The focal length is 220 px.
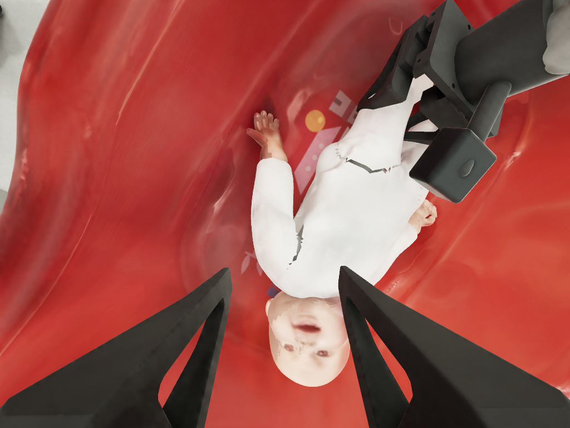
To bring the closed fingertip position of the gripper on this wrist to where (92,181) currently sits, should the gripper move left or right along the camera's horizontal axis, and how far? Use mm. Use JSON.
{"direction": "left", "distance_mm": 93}

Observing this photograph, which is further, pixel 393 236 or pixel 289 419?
pixel 289 419

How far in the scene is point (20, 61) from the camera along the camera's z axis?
382mm

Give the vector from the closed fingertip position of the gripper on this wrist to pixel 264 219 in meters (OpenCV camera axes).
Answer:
(-0.022, -0.027, 0.114)

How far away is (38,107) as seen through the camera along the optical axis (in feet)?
0.263

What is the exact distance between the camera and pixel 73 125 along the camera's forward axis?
8.5 centimetres

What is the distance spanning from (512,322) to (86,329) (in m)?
0.441

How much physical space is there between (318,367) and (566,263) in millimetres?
307

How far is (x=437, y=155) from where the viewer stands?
152mm

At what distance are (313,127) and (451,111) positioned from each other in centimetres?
15.7

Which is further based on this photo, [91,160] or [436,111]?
[436,111]

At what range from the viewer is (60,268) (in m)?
0.115

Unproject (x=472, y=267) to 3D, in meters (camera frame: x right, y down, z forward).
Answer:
(0.274, 0.078, 0.314)

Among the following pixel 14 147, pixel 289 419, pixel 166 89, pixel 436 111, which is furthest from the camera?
pixel 14 147

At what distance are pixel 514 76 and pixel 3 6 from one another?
0.710 m

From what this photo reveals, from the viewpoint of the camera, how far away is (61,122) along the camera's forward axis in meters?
0.083

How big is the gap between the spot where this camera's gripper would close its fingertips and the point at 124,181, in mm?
112

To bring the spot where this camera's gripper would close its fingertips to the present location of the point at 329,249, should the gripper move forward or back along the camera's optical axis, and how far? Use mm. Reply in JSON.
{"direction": "forward", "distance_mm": 117}

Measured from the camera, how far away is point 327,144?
12.03 inches

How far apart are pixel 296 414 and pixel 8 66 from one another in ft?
2.425

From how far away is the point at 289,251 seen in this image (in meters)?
0.229

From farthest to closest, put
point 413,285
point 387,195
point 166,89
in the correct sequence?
point 413,285 → point 387,195 → point 166,89

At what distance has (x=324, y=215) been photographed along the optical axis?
227 millimetres

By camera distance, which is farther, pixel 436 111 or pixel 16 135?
pixel 436 111

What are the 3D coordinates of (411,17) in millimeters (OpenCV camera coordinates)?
(168, -260, 285)

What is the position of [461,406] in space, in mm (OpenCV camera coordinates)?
(31, 34, 38)

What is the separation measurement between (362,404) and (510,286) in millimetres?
256
